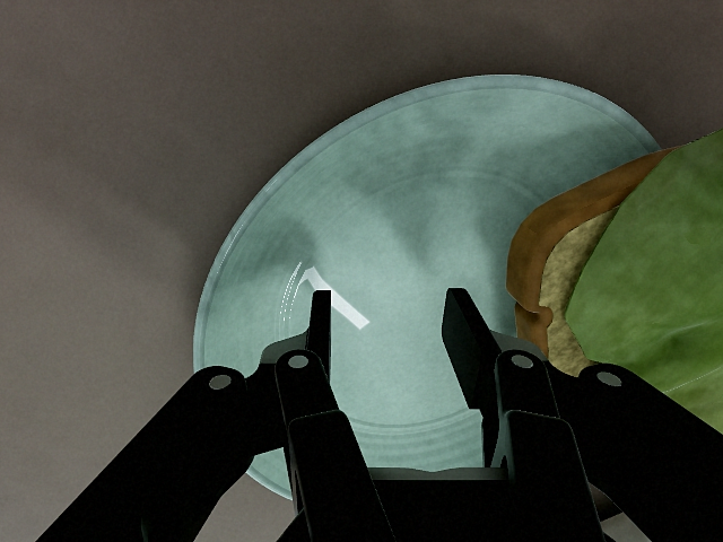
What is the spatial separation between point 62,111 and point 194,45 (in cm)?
4.5

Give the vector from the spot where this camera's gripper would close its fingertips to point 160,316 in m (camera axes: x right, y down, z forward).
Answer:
(-0.089, 0.004, 0.006)

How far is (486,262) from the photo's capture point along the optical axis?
17.5cm

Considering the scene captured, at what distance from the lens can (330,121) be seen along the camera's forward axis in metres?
0.14

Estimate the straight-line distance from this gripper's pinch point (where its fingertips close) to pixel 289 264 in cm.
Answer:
4.0

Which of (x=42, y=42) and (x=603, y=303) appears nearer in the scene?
(x=42, y=42)

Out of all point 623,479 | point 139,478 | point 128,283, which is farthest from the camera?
point 128,283

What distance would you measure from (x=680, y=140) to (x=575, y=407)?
14.6cm

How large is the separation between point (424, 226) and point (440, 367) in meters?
0.07

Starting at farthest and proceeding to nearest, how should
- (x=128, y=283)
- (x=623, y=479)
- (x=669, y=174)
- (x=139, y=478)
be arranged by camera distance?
(x=128, y=283)
(x=669, y=174)
(x=623, y=479)
(x=139, y=478)

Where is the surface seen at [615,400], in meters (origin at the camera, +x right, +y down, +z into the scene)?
(0.056, 0.029, 0.093)

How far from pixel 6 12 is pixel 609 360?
0.709ft

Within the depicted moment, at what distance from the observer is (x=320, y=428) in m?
0.08

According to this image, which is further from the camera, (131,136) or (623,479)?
(131,136)

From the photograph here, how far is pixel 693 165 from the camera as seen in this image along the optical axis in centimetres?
12.3

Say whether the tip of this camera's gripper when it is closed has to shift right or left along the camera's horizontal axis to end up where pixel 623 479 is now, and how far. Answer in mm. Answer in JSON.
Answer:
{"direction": "right", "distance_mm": 53}

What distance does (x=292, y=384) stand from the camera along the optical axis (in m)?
0.09

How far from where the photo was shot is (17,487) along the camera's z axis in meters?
0.17

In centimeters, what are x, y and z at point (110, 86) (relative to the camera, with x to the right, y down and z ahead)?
(-7.6, -5.6, 11.7)

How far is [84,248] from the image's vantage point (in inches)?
5.33

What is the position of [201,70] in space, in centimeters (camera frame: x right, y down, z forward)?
(-5.0, -6.2, 12.1)

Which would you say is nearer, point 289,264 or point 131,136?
point 131,136

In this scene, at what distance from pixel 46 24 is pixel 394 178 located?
0.373 feet

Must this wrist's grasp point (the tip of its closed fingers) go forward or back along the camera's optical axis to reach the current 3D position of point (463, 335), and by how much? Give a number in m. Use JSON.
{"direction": "back", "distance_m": 0.023}

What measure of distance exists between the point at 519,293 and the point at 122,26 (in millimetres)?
150

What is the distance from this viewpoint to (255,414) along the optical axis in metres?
0.09

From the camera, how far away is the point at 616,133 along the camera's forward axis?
0.14 m
